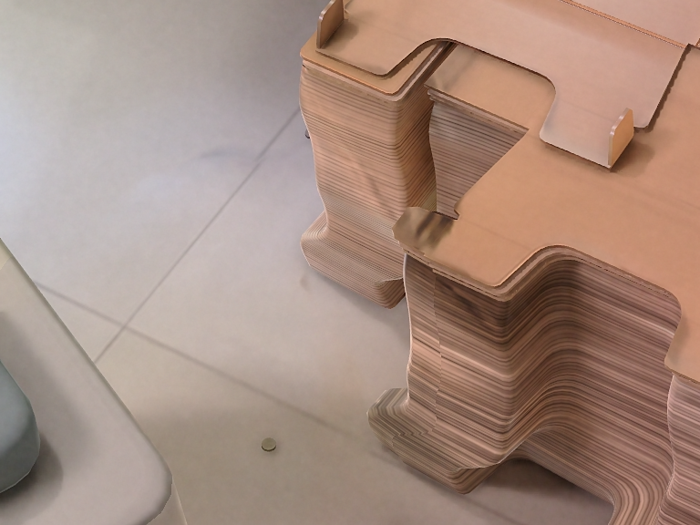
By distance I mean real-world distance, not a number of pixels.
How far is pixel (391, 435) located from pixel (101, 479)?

About 39 cm.

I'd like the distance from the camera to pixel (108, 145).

About 218 cm.

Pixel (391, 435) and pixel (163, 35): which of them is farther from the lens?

Pixel (163, 35).

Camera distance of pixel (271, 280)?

About 208 cm.

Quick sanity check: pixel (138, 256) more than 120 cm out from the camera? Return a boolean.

True

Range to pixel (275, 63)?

About 224 cm.

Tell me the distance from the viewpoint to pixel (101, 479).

About 160 cm.

